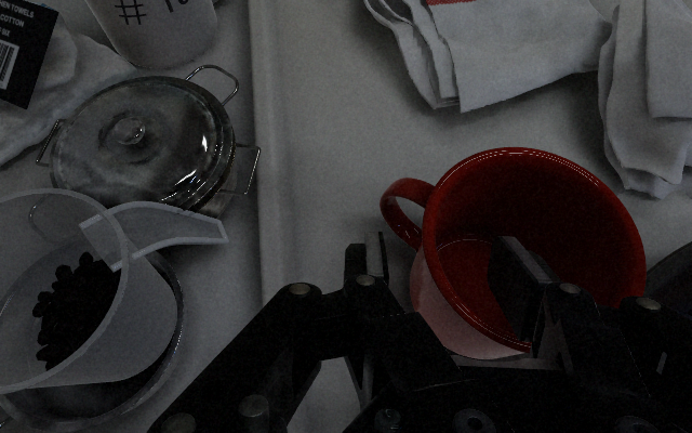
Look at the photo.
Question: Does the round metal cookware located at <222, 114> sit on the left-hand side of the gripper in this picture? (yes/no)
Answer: yes

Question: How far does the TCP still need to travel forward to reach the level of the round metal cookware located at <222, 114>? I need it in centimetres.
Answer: Around 10 centimetres to go.

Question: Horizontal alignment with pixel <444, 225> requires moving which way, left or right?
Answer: Right!

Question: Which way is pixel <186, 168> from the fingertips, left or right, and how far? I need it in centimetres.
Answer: Maybe 12 centimetres left.

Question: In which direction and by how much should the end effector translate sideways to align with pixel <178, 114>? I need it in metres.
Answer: 0.13 metres left, roughly.

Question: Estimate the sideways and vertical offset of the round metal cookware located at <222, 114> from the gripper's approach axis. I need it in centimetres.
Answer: Move the gripper 11 centimetres left and 4 centimetres up.

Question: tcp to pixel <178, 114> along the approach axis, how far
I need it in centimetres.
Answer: Approx. 9 centimetres.

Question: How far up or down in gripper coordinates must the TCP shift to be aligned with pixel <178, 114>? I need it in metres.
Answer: The up/down offset of pixel <178, 114> from the tool axis, in the gripper frame, is 0.04 metres up.

